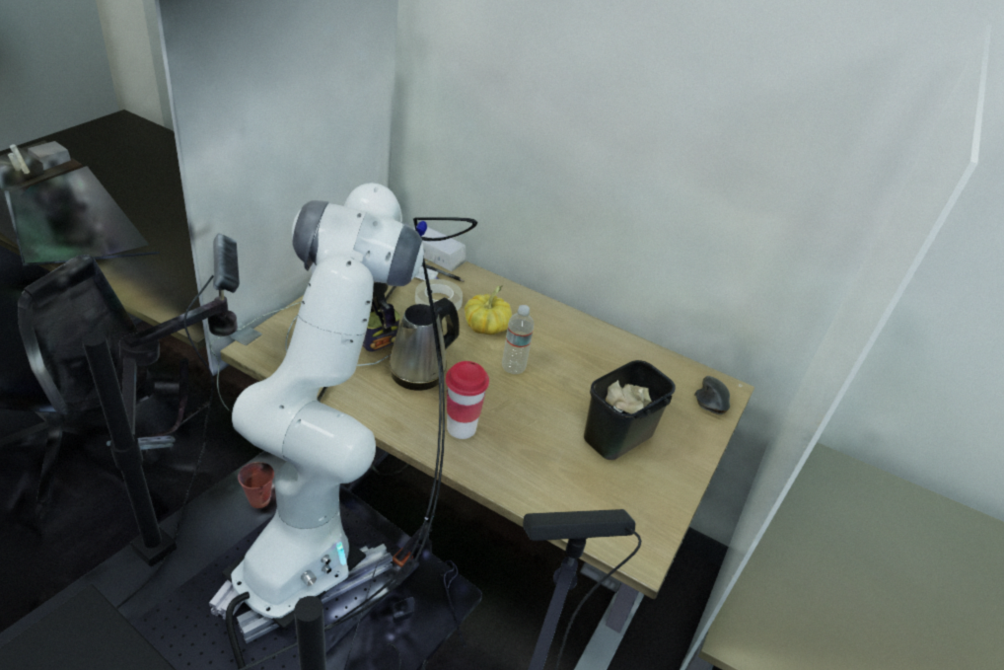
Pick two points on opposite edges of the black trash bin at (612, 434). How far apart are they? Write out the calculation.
Physical size ≈ 24.2 cm
Edges: (599, 453), (646, 362)
Apparent size = √((646 - 599)² + (453 - 362)²) = 102 px
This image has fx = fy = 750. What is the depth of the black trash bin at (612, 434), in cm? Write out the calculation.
Distance from the camera = focal length · physical size / apparent size = 750 · 24.2 / 102 = 177.9 cm
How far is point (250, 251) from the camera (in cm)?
184.7
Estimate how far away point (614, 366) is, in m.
1.995
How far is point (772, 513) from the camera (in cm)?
122.2
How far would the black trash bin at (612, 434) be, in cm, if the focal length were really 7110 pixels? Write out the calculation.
Distance from the camera = focal length · physical size / apparent size = 7110 · 24.2 / 102 = 1686.9 cm
